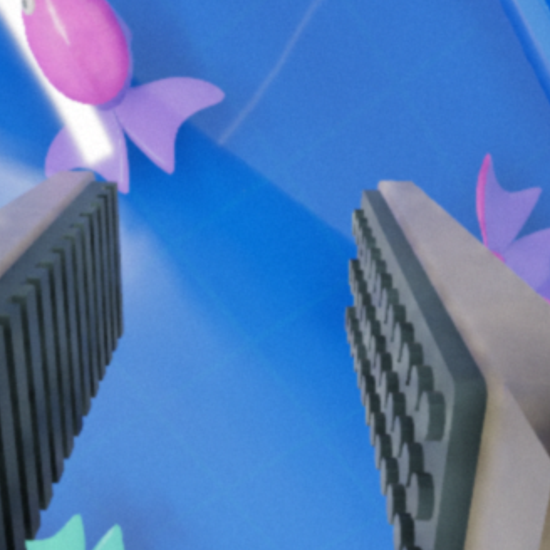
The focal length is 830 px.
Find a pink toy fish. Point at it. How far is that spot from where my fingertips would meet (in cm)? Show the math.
Where the fingertips would meet: pixel (234, 264), depth ≈ 10.1 cm
Pink toy fish: pixel (56, 31), depth ≈ 13.7 cm
Forward = object depth - fingertip depth = 13.7 - 10.1 = 3.6 cm
Right of the fingertips ≈ -3.1 cm
Down from the fingertips ≈ -4.3 cm
Straight-line distance = √(forward² + right² + down²) = √(3.6² + (-3.1)² + (-4.3)²) = 6.4 cm
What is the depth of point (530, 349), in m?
0.052
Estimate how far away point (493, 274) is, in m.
0.066
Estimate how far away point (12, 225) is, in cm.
7.5
